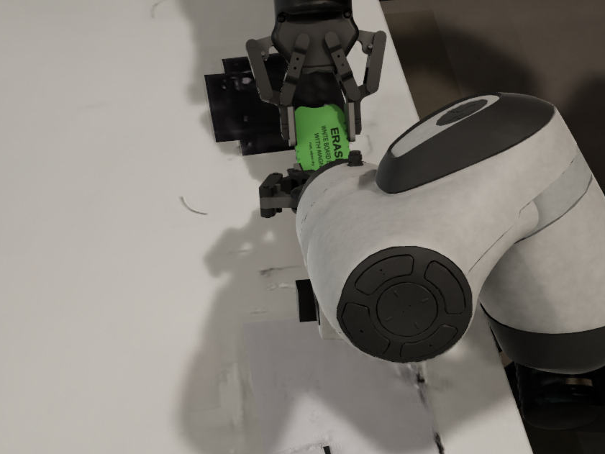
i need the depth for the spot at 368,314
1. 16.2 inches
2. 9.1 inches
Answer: 1
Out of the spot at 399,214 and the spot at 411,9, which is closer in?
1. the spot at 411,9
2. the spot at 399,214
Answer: 2
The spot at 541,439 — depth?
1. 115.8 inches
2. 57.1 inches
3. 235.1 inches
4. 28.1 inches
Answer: 2
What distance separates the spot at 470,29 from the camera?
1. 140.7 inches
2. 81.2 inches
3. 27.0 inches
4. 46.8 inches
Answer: 2
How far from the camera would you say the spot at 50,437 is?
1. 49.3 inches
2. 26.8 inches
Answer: 2
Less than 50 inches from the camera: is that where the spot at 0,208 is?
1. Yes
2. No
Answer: 1
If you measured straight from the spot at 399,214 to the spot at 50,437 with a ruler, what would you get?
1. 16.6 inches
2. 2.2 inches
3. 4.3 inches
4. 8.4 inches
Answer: 1
